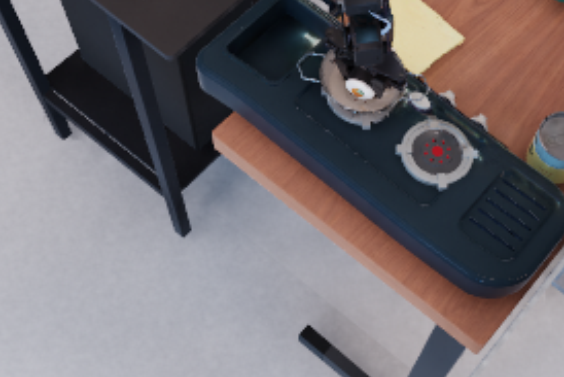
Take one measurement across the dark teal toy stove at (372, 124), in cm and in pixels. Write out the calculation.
Physical size ≈ 45.0 cm
Endpoints: (237, 18), (545, 260)
Size in pixels = √((545 - 237)² + (260 - 18)²) = 392 px
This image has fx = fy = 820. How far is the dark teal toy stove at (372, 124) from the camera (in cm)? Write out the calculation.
Distance = focal length · physical size / size in pixels = 820 · 45.0 / 392 = 94.1 cm
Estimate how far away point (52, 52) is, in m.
1.78
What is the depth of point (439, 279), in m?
0.92
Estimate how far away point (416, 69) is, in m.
1.00
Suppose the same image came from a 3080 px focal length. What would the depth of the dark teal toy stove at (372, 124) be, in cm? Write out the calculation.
Distance = focal length · physical size / size in pixels = 3080 · 45.0 / 392 = 353.6 cm
